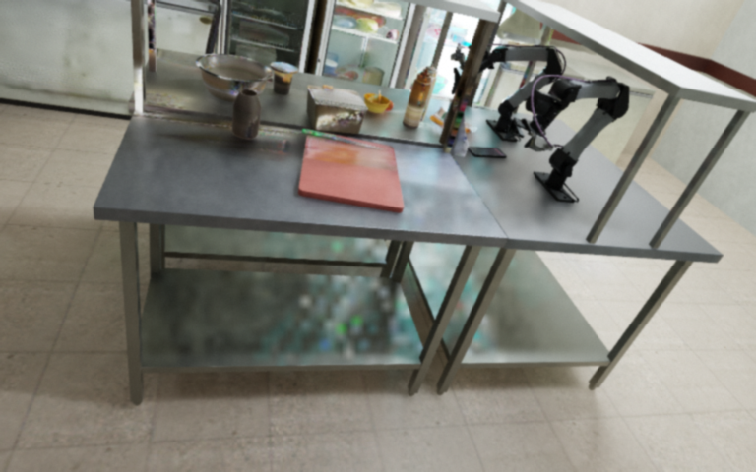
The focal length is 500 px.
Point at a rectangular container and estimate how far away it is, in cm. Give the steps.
Location: (337, 97)
Opposite edges: (311, 94), (363, 101)
Size in the image = √((363 − 311)² + (101 − 94)²) = 52 px
Actual size ≈ 20.3 cm
Distance from the camera = focal length × actual size ÷ size in the image = 500 × 20.3 ÷ 52 = 195.2 cm
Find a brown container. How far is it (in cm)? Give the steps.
Location: (244, 113)
Opposite edges: (247, 89), (247, 138)
Size in the image = 138 − 89 = 49 px
Actual size ≈ 16.2 cm
Distance from the camera = focal length × actual size ÷ size in the image = 500 × 16.2 ÷ 49 = 165.3 cm
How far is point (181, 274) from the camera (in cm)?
204.2
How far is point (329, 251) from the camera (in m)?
2.407
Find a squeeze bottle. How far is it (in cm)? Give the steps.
Location: (414, 107)
Opposite edges: (409, 128), (422, 82)
Size in the image = √((422 − 409)² + (128 − 82)²) = 48 px
Actual size ≈ 19.6 cm
Distance from the camera = focal length × actual size ÷ size in the image = 500 × 19.6 ÷ 48 = 204.2 cm
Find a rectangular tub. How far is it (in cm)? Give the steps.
Location: (318, 120)
Opposite edges: (307, 107), (360, 127)
Size in the image = √((360 − 307)² + (127 − 107)²) = 57 px
Actual size ≈ 22.0 cm
Distance from the camera = focal length × actual size ÷ size in the image = 500 × 22.0 ÷ 57 = 193.0 cm
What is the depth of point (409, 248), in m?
2.223
